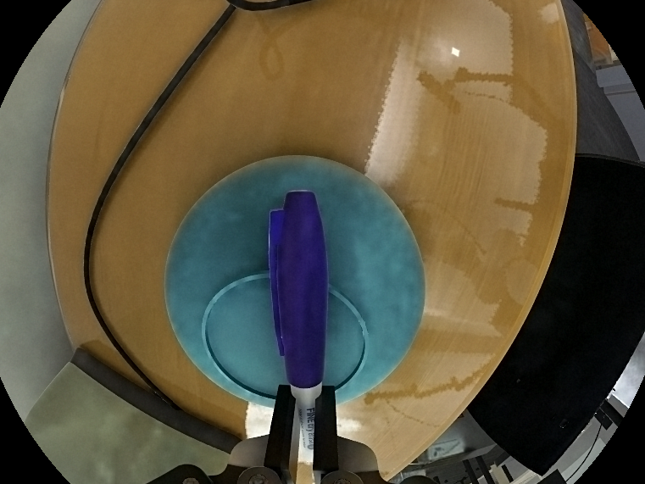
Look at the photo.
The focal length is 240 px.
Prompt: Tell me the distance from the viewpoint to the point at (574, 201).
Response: Approximately 18.0 centimeters

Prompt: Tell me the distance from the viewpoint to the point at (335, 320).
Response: Approximately 9.3 centimeters

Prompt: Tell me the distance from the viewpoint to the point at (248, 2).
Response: Approximately 8.4 centimeters

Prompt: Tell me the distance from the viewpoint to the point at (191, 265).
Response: Approximately 9.1 centimeters

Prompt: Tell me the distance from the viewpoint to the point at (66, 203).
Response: Approximately 13.8 centimeters

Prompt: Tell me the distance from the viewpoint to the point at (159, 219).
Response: Approximately 14.7 centimeters

